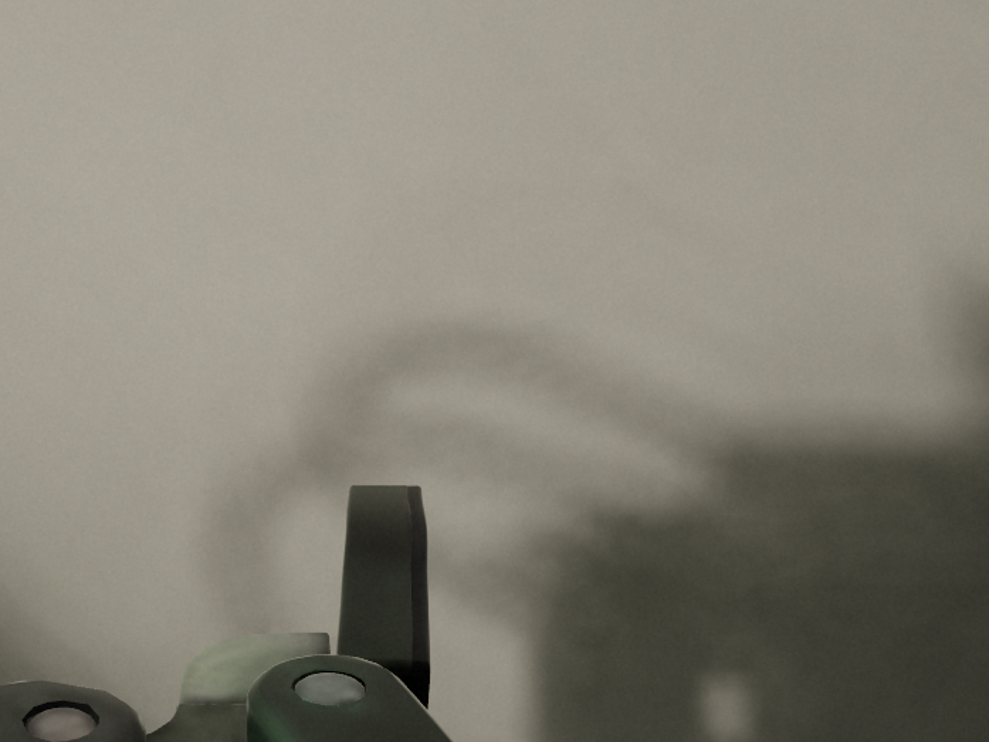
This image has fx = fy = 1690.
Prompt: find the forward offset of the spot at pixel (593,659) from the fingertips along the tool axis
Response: 11.7 cm.

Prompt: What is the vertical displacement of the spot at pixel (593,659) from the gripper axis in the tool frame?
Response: Down by 7.5 cm.

